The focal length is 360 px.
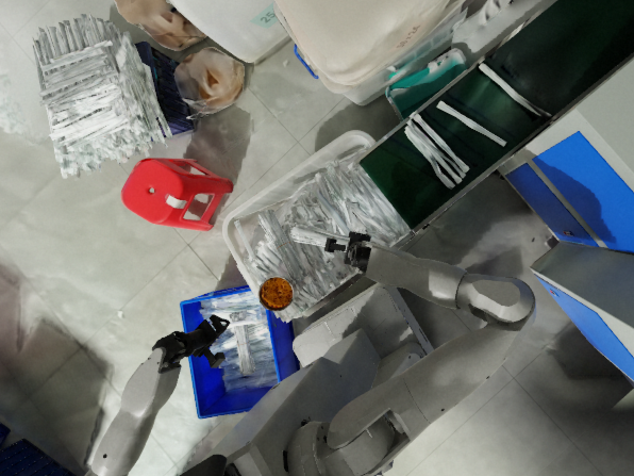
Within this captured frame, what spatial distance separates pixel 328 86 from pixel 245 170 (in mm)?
758

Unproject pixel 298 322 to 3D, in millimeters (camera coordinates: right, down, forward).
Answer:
(-48, 413, 1979)

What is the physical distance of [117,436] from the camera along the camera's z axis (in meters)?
1.164

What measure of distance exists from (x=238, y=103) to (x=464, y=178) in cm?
132.2

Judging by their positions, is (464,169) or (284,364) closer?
(464,169)

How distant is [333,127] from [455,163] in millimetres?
810

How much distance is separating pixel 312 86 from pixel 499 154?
43.07 inches

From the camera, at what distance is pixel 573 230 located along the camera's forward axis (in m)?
1.132

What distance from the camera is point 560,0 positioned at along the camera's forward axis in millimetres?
1077

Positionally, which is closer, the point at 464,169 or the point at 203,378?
the point at 464,169

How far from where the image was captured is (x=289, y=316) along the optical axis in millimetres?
1524

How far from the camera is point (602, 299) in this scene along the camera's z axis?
2.598 feet

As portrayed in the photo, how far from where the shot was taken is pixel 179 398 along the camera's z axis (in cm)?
221.5

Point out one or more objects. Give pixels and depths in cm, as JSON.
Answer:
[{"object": "green conveyor belt", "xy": [615, 1], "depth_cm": 100.7}, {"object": "red plastic stool", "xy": [168, 185], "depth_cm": 178.7}, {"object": "blue panel", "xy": [565, 232], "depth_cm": 122.6}]

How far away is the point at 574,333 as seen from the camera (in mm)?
1525

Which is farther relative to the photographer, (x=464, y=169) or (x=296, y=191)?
(x=296, y=191)

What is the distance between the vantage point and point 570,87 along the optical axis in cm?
107.5

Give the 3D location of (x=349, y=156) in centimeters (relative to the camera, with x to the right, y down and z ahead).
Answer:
(16.9, -37.4, 160.4)
